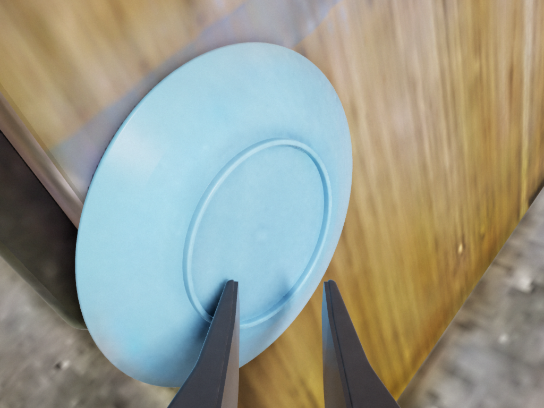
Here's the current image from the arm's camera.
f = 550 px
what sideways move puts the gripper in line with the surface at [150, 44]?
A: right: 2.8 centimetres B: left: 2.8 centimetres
B
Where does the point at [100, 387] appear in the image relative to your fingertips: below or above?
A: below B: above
A
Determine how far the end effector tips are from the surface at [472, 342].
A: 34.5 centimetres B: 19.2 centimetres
B
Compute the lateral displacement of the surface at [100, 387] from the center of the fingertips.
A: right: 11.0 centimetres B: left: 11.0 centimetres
B
